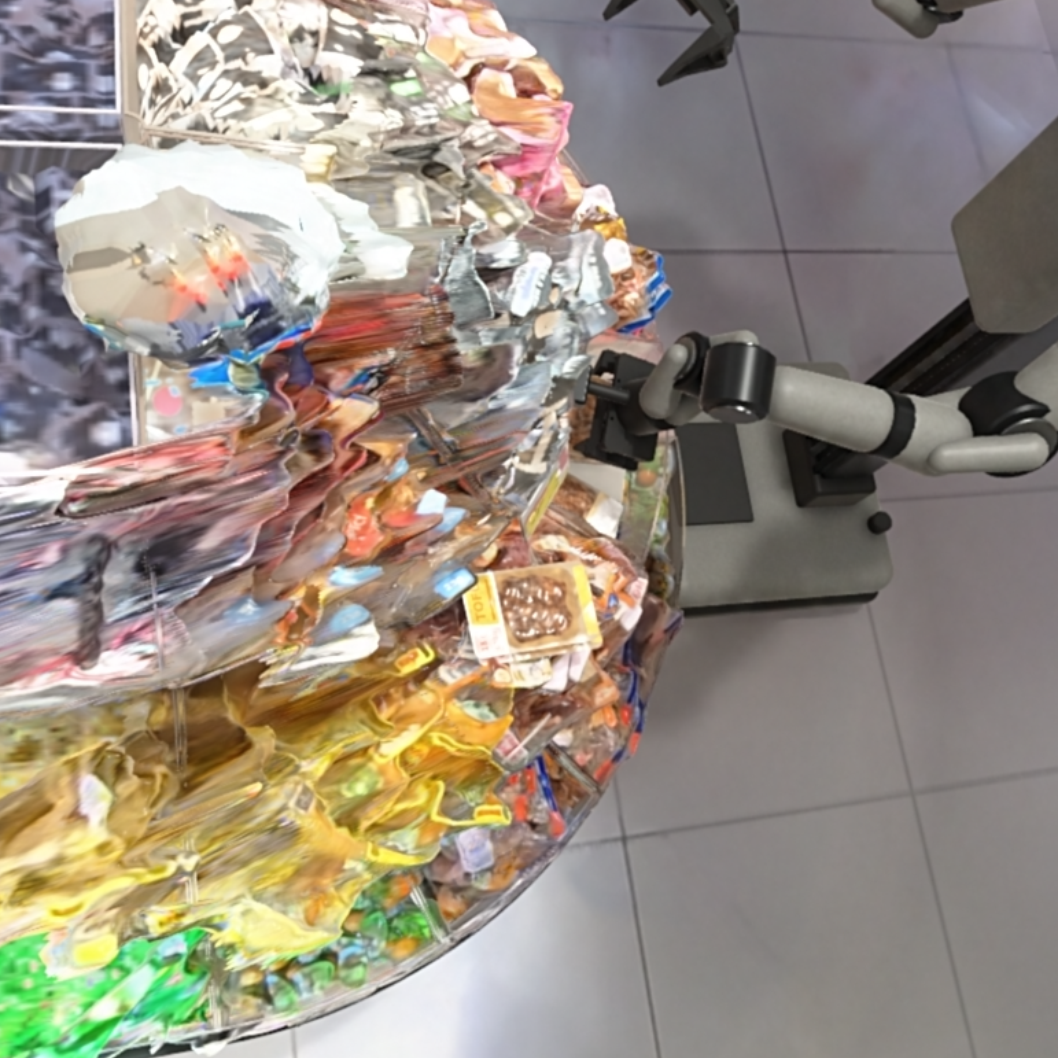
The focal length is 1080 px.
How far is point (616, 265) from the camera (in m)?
1.126
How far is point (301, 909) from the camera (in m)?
0.910
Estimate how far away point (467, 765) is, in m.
0.942
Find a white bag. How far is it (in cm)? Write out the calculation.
Position in the image: (187, 260)
Edges: (55, 229), (333, 277)
Size in the image = √((333 − 55)² + (277 − 229)²) = 282 px
Physical size ≈ 17.0 cm
Distance = focal length × physical size / size in the image = 1080 × 17.0 / 282 = 65.1 cm
